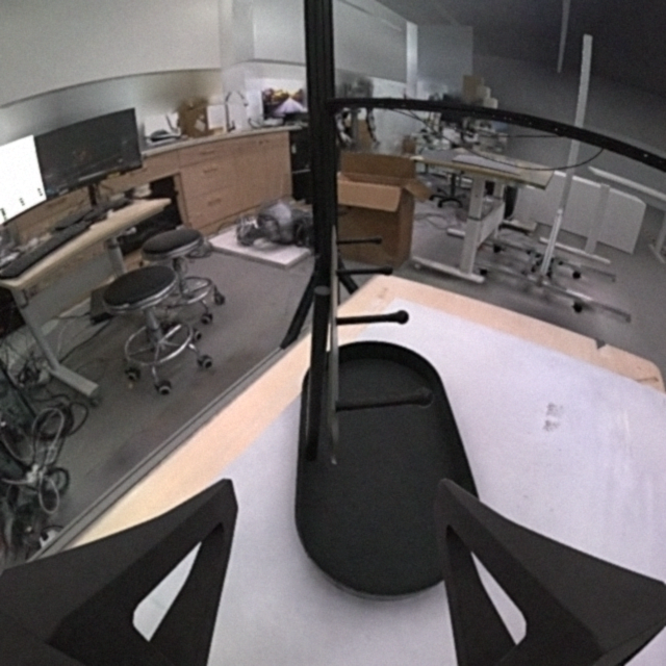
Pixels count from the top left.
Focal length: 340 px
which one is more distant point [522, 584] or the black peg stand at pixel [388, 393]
the black peg stand at pixel [388, 393]

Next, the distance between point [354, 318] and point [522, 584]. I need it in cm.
~16.1 centimetres

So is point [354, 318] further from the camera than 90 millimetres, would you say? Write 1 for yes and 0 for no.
1

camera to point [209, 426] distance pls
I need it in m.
~0.387 metres

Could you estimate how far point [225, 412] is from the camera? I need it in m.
~0.405 metres

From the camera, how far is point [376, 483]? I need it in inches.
~11.7 inches

